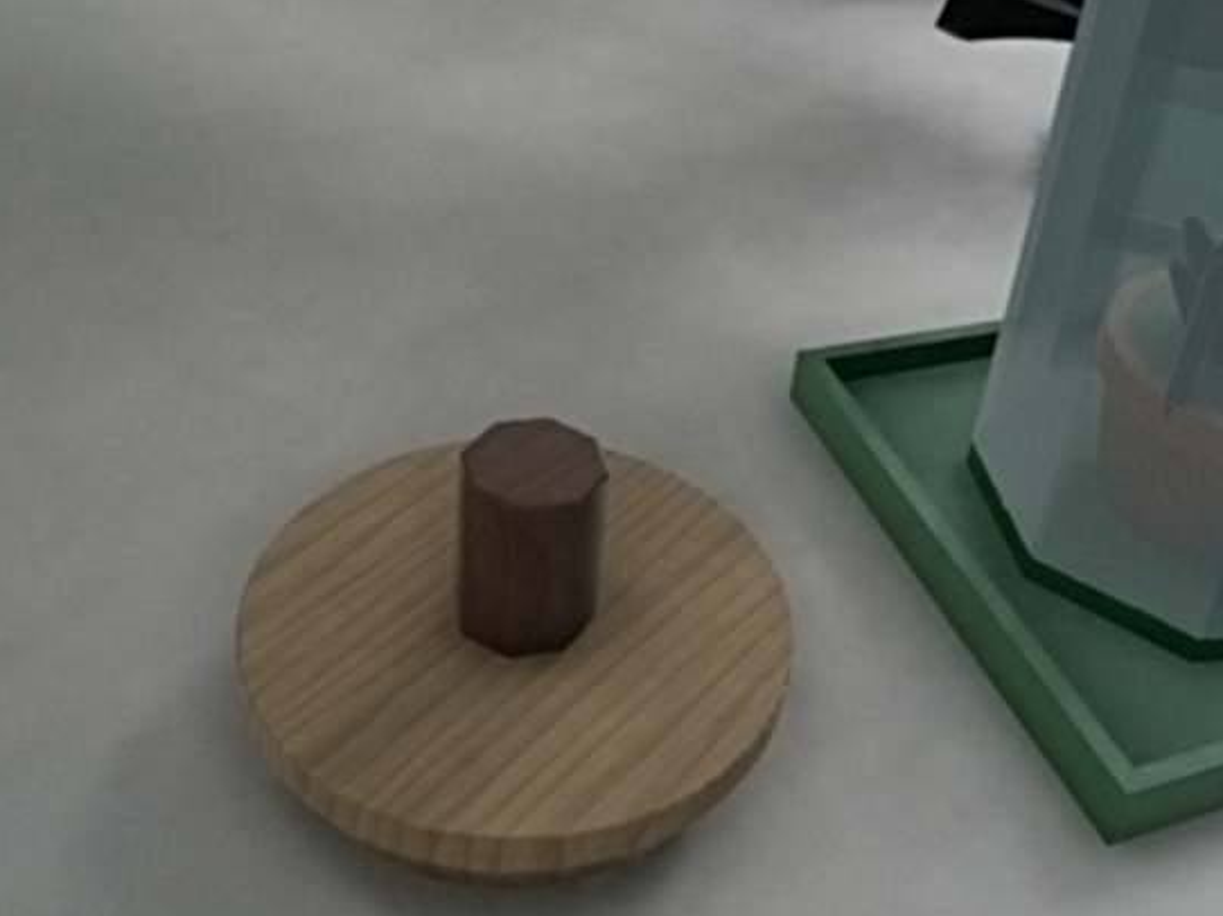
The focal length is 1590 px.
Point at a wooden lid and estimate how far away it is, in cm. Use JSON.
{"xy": [549, 736], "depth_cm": 21.9}
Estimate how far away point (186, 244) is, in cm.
34.6
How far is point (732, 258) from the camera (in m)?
0.37
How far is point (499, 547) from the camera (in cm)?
22.0
